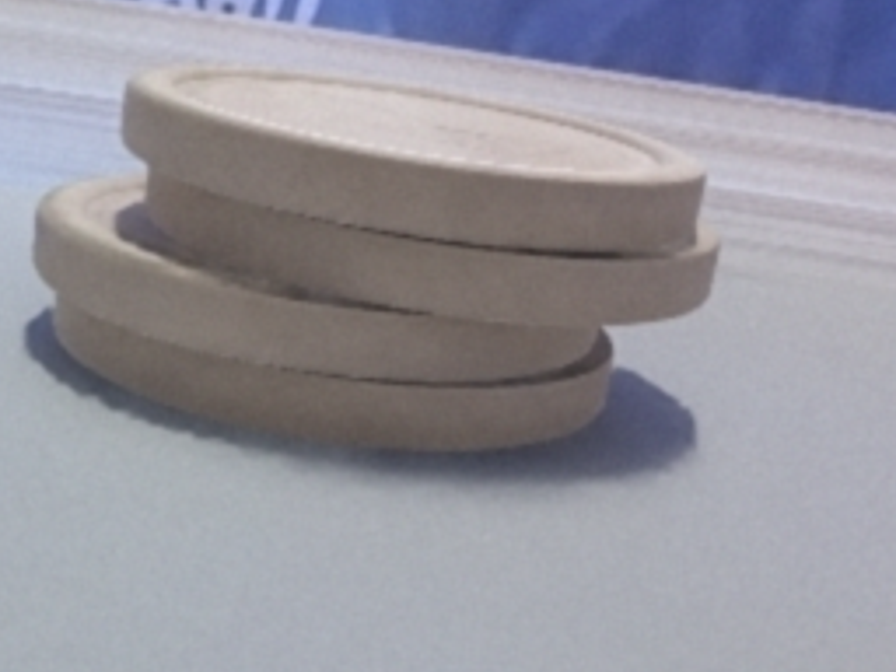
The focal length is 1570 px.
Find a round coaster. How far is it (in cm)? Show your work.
Location: (323, 246)
Endpoints: (161, 228), (713, 280)
Span in pixels = √((713 − 161)² + (280 − 228)²) = 554 px
Physical span ≈ 7.0 cm
Depth = focal length × physical span / span in pixels = 1570 × 7.0 / 554 = 19.8 cm
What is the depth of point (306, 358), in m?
0.183
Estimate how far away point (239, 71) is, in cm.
23.3
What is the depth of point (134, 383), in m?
0.194
